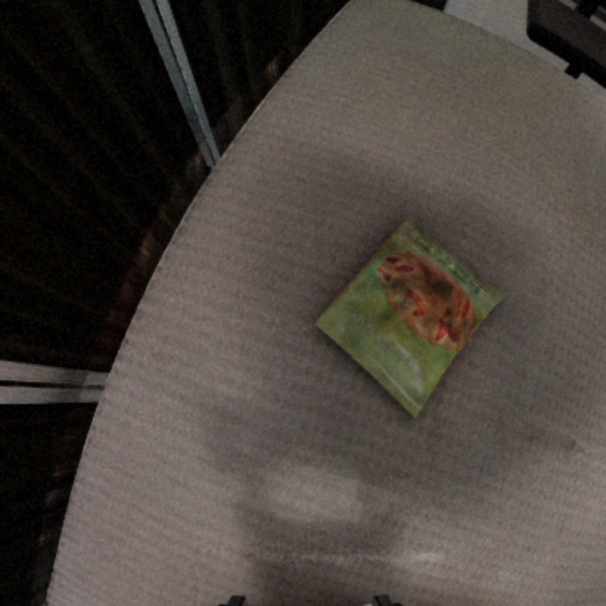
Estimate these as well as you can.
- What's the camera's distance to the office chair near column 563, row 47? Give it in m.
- The depth is 0.718 meters.
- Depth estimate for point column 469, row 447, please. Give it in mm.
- Estimated at 218 millimeters.
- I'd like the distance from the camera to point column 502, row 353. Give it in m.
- That's 0.235 meters.
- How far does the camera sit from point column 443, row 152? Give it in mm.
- Roughly 276 millimeters from the viewpoint.
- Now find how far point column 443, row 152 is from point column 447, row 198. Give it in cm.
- approx 4.7 centimeters
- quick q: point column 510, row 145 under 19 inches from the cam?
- yes
